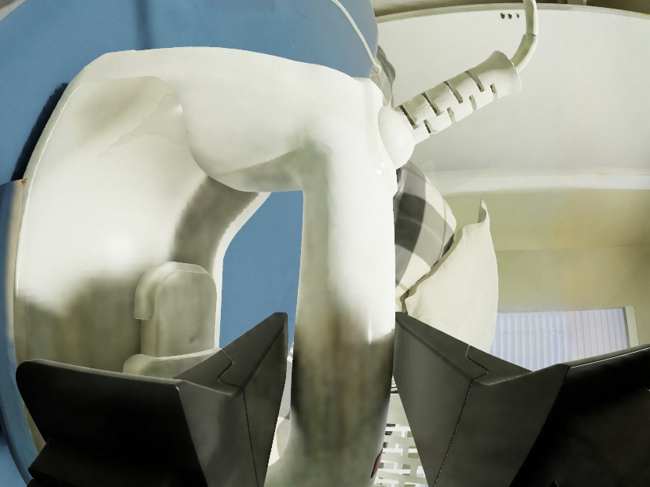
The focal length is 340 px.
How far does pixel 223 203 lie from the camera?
4.86 inches

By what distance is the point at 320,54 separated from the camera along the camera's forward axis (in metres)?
0.40

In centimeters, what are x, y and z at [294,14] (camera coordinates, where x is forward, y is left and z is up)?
(32.9, 3.2, 26.3)

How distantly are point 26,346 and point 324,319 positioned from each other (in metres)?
0.09

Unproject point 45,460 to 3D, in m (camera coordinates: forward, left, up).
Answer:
(0.029, 0.040, -0.031)

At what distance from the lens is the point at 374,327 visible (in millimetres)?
80

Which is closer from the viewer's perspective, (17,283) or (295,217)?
(17,283)

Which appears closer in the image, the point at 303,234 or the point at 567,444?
the point at 567,444

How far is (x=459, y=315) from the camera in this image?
2.449ft

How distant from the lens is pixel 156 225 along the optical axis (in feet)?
0.34

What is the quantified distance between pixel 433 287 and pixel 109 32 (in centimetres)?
69.2

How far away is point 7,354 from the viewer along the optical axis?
0.07m

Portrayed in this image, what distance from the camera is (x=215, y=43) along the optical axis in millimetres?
210

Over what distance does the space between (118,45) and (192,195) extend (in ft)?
0.37

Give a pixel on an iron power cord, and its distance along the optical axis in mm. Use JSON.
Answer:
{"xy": [464, 86], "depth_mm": 84}

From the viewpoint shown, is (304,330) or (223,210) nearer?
(304,330)

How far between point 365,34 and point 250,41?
50.6cm

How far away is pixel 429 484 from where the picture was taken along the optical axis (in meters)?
0.07
